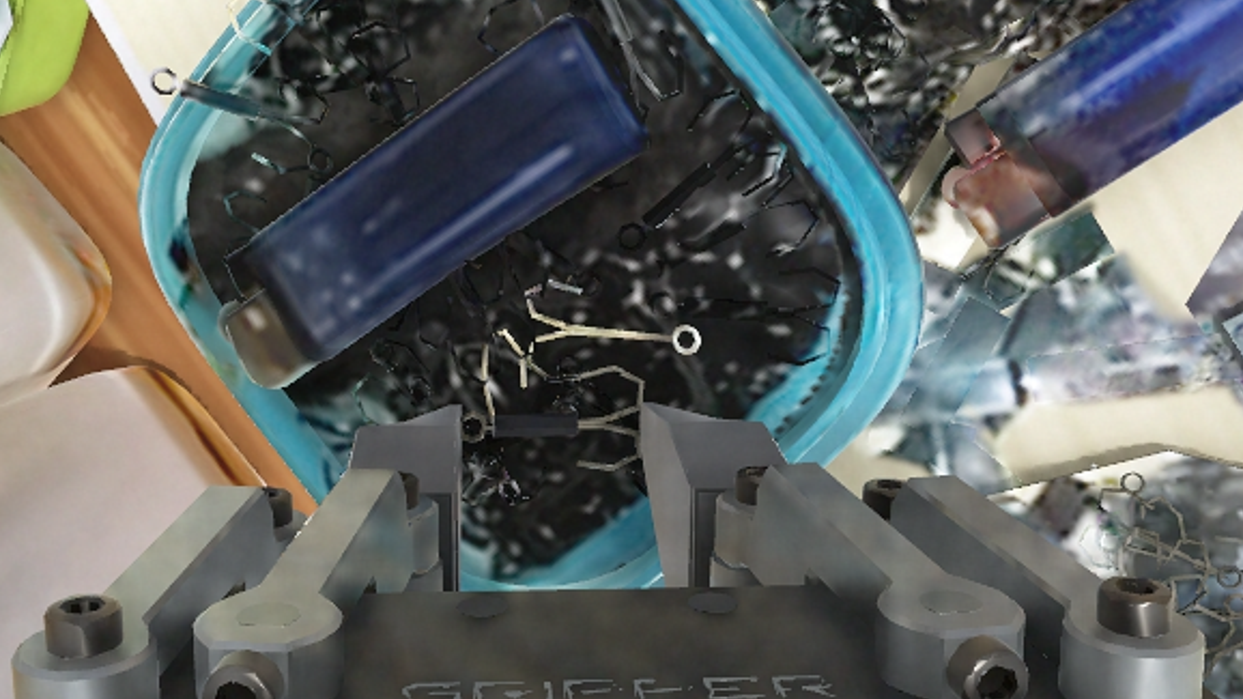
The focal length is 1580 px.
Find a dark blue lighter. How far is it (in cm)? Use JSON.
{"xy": [315, 257], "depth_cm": 24.4}
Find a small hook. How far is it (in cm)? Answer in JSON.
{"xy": [560, 422], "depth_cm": 22.5}
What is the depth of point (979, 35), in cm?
27.0
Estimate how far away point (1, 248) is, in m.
0.642
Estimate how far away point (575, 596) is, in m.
0.139
